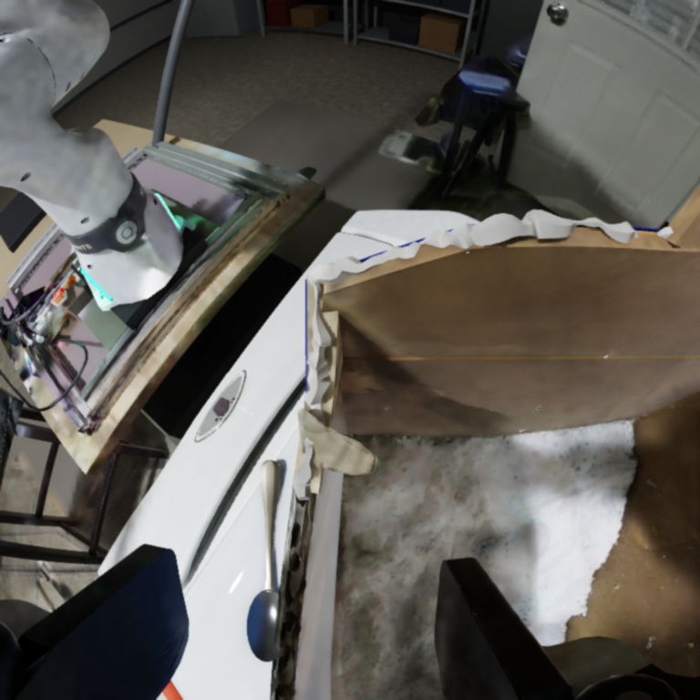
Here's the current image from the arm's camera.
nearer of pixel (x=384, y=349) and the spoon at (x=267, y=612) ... pixel (x=384, y=349)
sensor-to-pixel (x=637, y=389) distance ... 9.0 cm
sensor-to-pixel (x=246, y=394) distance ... 36.2 cm
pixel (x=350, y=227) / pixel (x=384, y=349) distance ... 44.8 cm
